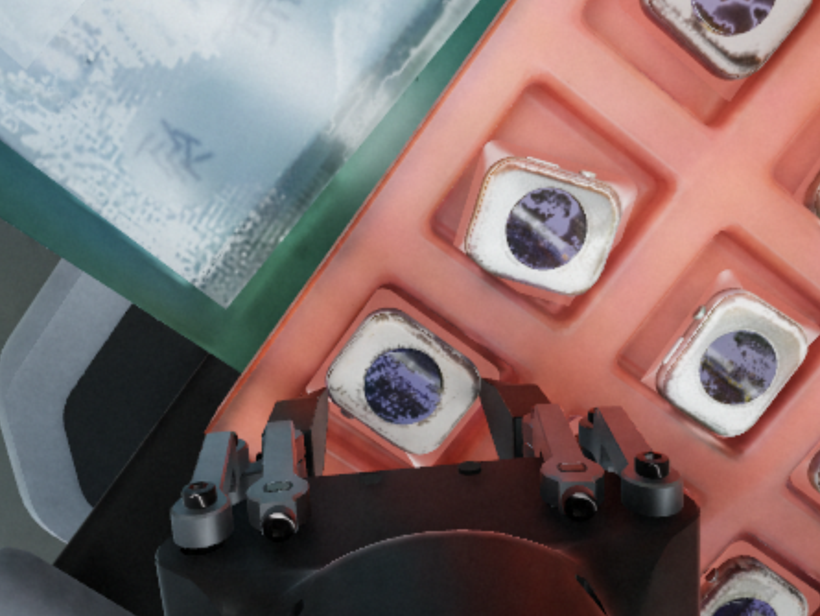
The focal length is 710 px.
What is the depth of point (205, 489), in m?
0.118
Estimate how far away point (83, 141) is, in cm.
23.4
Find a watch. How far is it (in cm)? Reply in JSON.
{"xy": [421, 397], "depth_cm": 22.8}
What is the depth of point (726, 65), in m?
0.212
